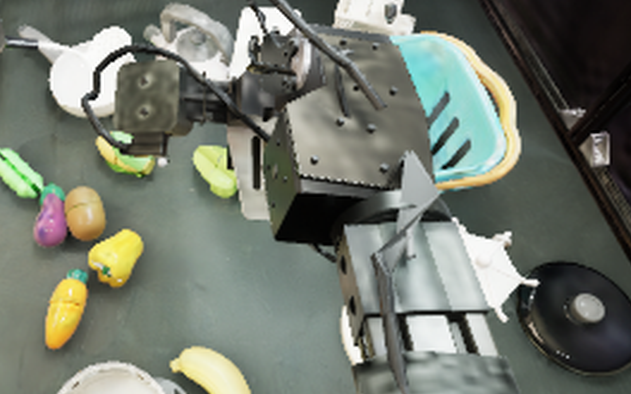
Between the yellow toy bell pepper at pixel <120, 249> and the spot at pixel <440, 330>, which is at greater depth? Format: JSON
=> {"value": "yellow toy bell pepper at pixel <120, 249>"}
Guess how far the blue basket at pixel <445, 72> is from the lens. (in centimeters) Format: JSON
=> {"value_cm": 72.7}
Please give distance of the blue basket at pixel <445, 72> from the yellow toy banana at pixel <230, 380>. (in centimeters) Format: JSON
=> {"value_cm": 41.0}
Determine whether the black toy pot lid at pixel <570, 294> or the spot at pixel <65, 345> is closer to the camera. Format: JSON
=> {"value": "spot at pixel <65, 345>"}
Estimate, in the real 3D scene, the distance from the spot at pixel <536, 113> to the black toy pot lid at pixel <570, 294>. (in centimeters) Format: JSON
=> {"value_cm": 24.3}
